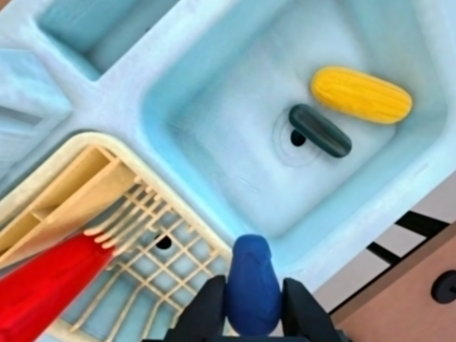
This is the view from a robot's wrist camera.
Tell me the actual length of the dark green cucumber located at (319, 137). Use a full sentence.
The physical length of the dark green cucumber located at (319, 137) comes to roughly 6.9 centimeters.

